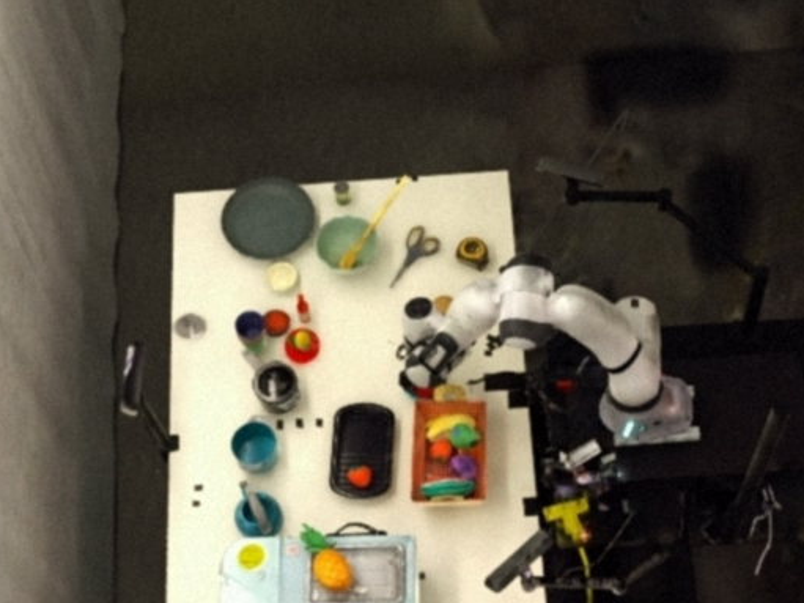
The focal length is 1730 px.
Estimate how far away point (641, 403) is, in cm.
409.1
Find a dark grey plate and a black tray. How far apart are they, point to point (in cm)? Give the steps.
Dark grey plate: at (269, 208), depth ≈ 472.0 cm
Black tray: at (356, 429), depth ≈ 438.4 cm
Offset across the image ≈ 61.8 cm
Depth offset = 472.0 - 438.4 = 33.6 cm
Total distance = √(offset across the image² + depth offset²) = √(61.8² + 33.6²) = 70.3 cm
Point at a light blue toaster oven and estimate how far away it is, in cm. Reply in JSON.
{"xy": [279, 573], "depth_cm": 399.3}
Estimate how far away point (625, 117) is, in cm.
568.7
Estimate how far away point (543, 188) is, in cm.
559.3
